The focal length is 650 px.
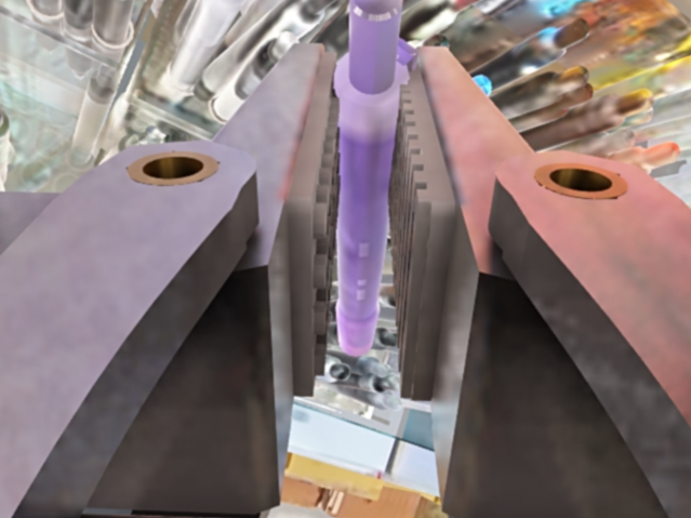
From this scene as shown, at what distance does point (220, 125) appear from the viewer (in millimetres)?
244

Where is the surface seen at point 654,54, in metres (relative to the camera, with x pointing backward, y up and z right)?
(-0.235, 0.072, 0.109)

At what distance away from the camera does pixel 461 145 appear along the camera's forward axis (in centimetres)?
6.2

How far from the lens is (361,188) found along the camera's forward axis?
10.3cm

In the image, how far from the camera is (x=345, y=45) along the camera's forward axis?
0.615 feet

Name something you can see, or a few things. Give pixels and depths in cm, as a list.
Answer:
- white pen [220, 10]: 17.1 cm

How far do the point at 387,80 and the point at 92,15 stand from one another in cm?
17.2

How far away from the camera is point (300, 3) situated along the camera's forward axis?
164mm

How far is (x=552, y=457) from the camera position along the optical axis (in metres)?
0.049

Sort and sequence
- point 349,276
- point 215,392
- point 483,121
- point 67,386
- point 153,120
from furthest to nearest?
point 153,120
point 349,276
point 483,121
point 215,392
point 67,386

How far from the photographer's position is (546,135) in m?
0.221

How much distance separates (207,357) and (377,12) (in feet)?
0.152

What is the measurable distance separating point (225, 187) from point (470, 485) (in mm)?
30

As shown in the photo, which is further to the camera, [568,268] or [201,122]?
[201,122]

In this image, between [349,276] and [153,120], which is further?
[153,120]

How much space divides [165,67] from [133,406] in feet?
0.745

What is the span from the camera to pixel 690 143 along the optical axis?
30.0cm

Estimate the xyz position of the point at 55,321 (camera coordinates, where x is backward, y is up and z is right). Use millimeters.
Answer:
(-28, -3, -13)
